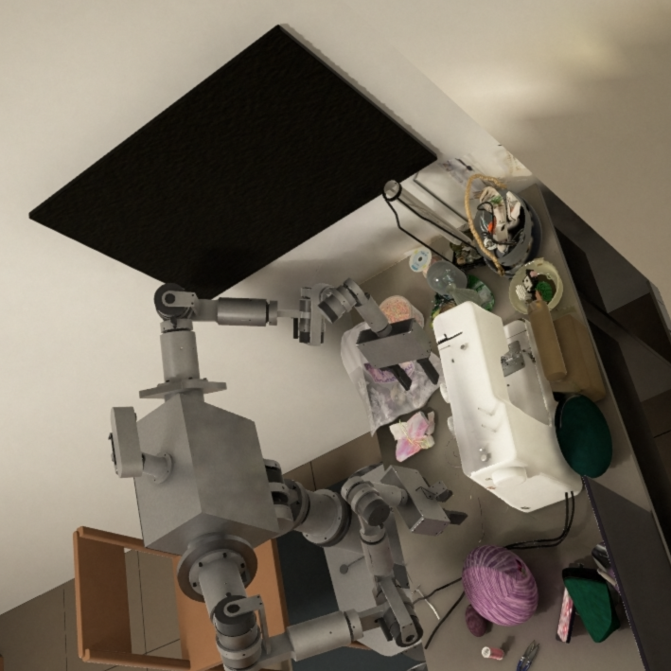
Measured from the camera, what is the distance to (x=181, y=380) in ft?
7.525

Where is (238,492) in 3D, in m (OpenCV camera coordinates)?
(-0.206, 0.335, 2.189)

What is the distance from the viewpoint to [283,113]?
2078 millimetres

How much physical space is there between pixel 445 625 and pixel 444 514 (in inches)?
12.67

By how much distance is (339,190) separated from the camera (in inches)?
91.40

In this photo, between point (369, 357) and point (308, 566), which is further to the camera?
point (308, 566)

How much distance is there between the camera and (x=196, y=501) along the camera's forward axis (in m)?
2.072

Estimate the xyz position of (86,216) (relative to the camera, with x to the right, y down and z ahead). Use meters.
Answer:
(-0.543, -0.260, 2.245)

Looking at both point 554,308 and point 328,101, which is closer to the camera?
point 328,101

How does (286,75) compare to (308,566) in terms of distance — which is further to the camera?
(308,566)

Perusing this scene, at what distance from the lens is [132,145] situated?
6.829ft

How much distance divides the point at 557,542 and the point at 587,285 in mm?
760

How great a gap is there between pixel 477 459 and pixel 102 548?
1.431 meters

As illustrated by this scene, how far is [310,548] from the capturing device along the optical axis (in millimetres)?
3464

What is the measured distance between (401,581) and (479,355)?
1.022 metres

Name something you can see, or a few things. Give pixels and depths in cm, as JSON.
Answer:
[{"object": "purple yarn ball", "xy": [494, 591], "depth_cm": 204.2}, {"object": "dark green pouch", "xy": [597, 592], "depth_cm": 190.3}, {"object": "brown roll", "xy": [548, 351], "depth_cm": 212.9}]

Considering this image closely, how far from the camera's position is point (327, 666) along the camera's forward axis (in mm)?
3271

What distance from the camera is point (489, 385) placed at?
2.001 m
